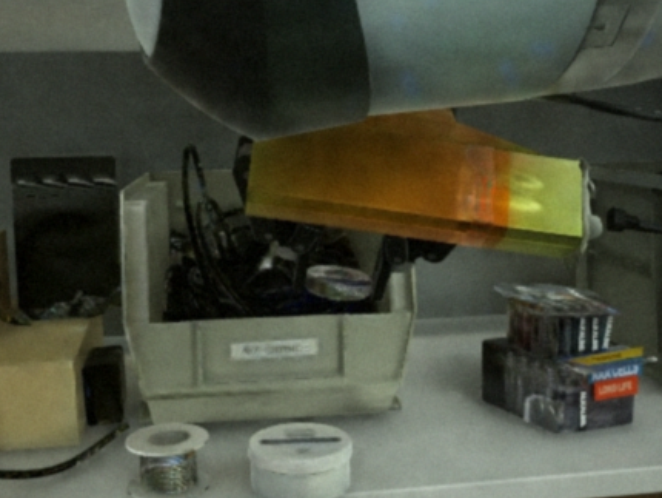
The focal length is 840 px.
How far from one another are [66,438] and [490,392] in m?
0.320

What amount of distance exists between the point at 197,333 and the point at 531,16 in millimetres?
415

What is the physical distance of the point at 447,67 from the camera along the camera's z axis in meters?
0.217

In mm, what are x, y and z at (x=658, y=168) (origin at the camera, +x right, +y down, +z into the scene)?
(342, -84, 886)

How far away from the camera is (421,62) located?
212 millimetres

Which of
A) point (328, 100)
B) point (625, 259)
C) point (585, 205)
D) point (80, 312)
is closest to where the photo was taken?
point (328, 100)

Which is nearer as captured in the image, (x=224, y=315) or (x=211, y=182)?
(x=224, y=315)

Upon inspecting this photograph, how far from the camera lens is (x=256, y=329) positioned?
23.29 inches

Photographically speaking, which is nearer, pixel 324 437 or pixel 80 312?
pixel 324 437

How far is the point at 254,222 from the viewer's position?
0.457 meters

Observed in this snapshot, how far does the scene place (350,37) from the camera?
0.648 feet

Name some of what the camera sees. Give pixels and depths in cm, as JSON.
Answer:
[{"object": "battery pack", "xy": [561, 336], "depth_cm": 61.7}, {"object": "grey bin", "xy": [271, 384], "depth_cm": 59.2}]

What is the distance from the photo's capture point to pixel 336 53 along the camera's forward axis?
0.653ft

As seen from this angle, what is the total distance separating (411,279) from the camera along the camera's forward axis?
1.980ft

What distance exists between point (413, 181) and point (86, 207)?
1.570 feet

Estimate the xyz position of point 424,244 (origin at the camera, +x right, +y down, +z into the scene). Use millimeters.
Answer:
(52, -3, 473)

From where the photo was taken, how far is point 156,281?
2.154ft

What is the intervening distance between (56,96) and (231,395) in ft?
1.406
